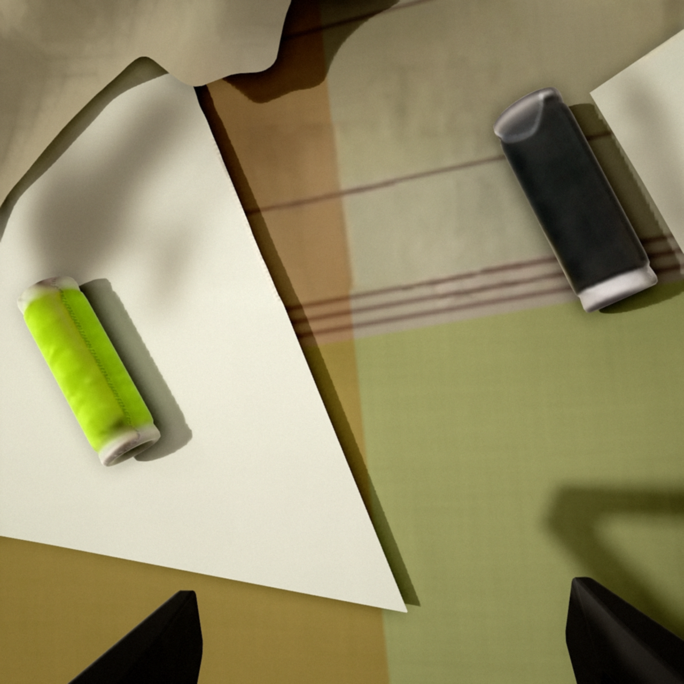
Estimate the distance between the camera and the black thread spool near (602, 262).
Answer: 16 centimeters
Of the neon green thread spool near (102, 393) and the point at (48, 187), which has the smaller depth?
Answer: The neon green thread spool near (102, 393)
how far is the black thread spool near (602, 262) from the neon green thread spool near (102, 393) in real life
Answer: 16 centimeters
